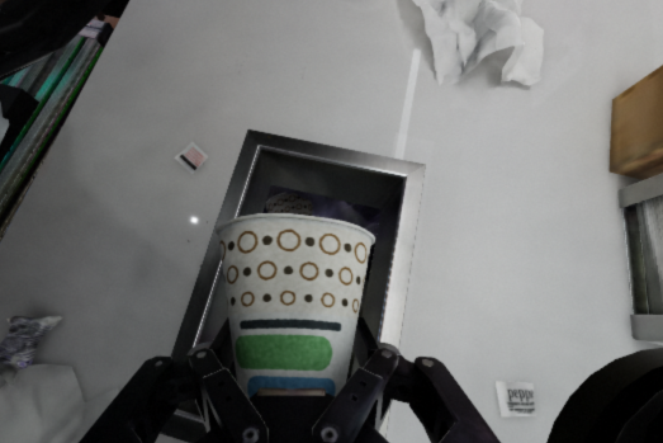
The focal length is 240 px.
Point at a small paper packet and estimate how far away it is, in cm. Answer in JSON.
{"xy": [511, 401], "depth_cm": 18.7}
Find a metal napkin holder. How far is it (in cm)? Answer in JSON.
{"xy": [654, 185], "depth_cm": 20.1}
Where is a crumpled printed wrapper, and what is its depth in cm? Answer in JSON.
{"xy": [17, 342], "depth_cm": 19.6}
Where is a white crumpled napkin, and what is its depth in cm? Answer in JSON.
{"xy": [484, 19], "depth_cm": 24.5}
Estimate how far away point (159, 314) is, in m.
0.21
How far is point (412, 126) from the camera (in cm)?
25.0
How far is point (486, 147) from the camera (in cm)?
24.2
